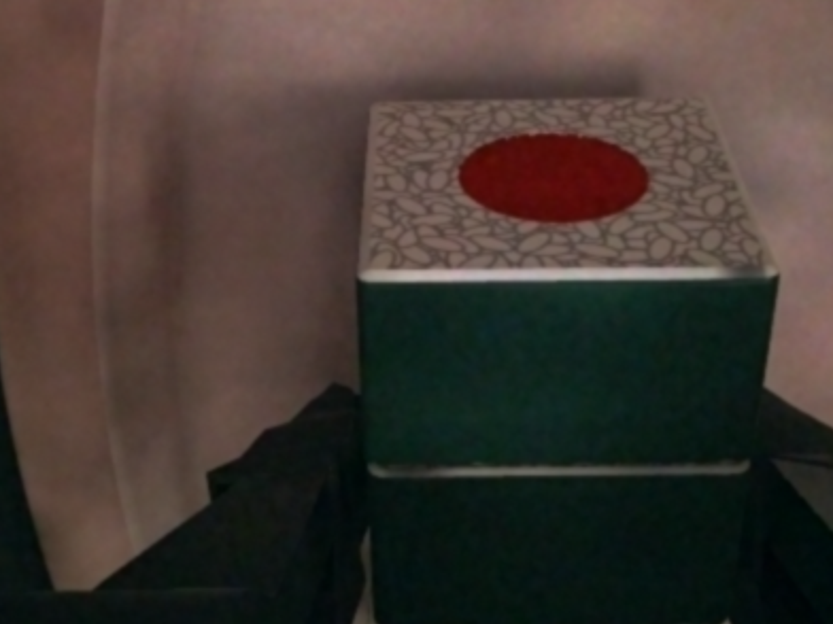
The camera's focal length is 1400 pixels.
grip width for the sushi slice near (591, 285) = 37 mm
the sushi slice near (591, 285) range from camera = 121 mm
